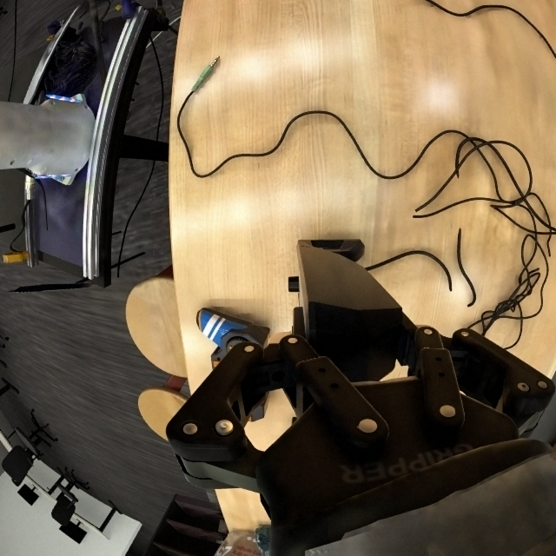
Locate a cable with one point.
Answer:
(495, 316)

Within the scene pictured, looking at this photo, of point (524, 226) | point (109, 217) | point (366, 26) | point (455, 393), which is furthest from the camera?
point (109, 217)

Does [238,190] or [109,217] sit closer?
[238,190]

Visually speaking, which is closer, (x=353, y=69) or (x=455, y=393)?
(x=455, y=393)

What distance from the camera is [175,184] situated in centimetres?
29.4

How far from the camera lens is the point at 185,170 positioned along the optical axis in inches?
11.29

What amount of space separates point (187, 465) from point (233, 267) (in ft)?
0.839

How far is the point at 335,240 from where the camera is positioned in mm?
259

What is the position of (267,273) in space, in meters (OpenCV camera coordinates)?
(-0.012, -0.005, 0.306)

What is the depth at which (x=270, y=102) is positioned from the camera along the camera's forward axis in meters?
0.248

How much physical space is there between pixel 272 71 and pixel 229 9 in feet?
0.375

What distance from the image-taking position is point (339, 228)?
27.6 cm

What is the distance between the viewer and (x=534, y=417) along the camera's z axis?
0.061 meters

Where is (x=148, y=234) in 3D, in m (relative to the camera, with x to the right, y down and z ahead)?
(-0.712, -0.242, 1.397)

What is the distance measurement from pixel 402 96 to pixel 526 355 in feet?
1.234

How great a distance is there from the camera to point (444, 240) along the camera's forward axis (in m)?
0.256

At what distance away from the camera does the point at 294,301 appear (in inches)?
12.19

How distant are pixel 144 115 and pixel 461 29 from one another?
1504 mm
